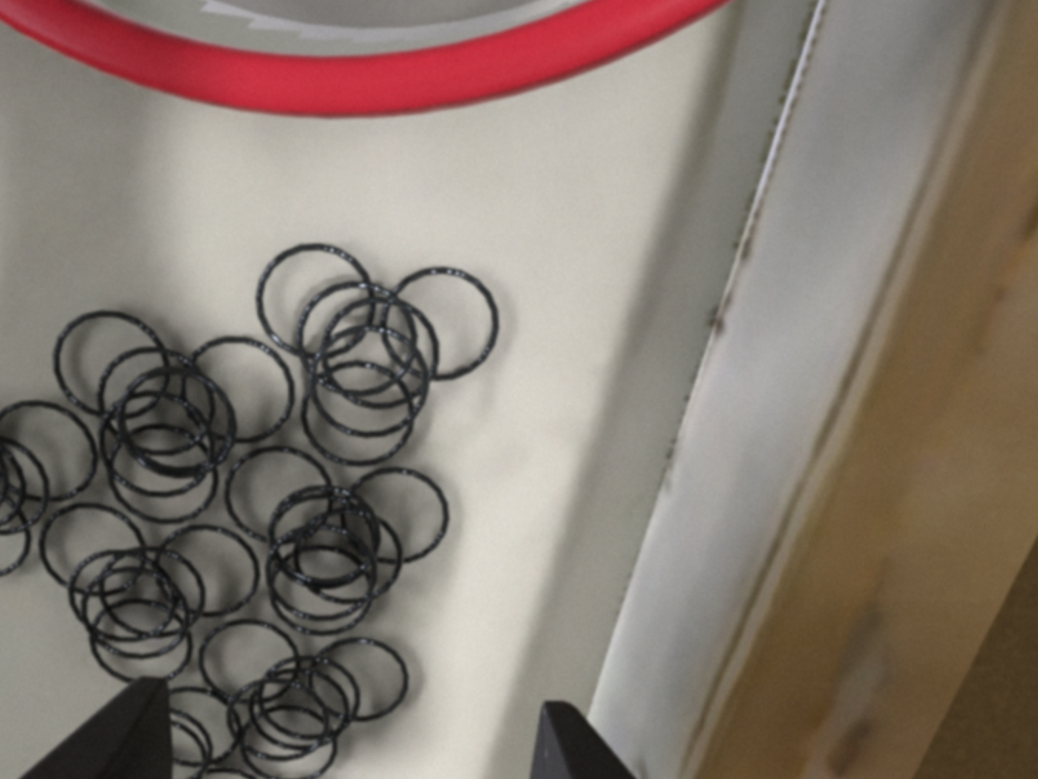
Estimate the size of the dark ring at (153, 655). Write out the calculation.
Actual size ≈ 1.9 cm
Edges: (80, 613), (190, 613)
Size in the image = 190 - 80 = 110 px
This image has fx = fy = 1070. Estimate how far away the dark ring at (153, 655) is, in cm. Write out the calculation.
Distance = focal length × actual size / size in the image = 1070 × 1.9 / 110 = 18.5 cm
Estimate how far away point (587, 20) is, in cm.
9.2
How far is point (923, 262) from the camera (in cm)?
10.9
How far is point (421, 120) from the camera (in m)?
0.16
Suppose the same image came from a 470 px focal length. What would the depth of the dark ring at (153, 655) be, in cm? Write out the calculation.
Distance = focal length × actual size / size in the image = 470 × 1.9 / 110 = 8.1 cm
